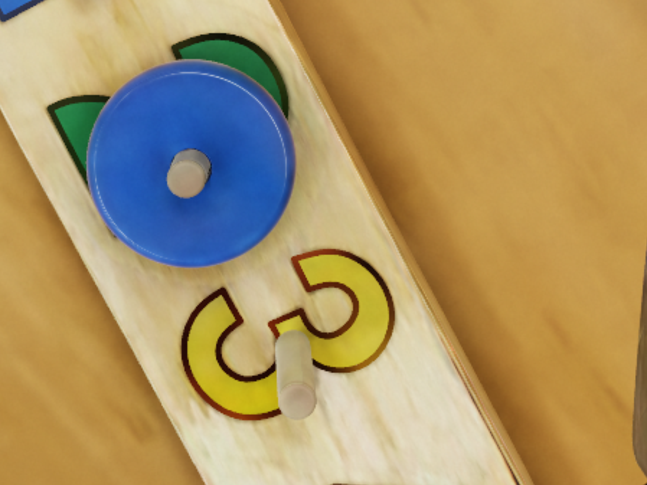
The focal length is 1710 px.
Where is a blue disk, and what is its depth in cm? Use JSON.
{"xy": [208, 115], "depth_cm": 30.6}
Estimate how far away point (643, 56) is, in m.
0.322
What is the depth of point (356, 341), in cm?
32.3
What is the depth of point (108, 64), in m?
0.316
